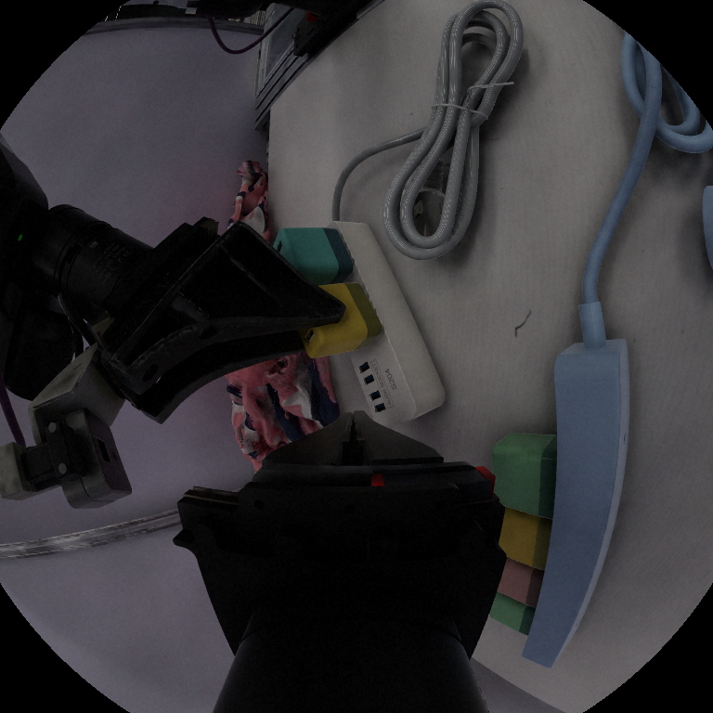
Estimate the distance that separates the yellow plug at (350, 336) and the long blue power strip at (574, 527). Give it in centimetres. Tell me briefly.
My estimate is 16 centimeters.

How far away does pixel (256, 119) sit from the point where this was shot? Give it in centimetres. Tell me briefly.
39 centimeters, roughly.

Guess how far the white power strip at (395, 363) is from the lens. Give it in centimetres. Tell me briefly.
It's about 18 centimeters away.

The yellow plug at (350, 336) closer than the long blue power strip at (574, 527)? Reply YES or NO.
NO

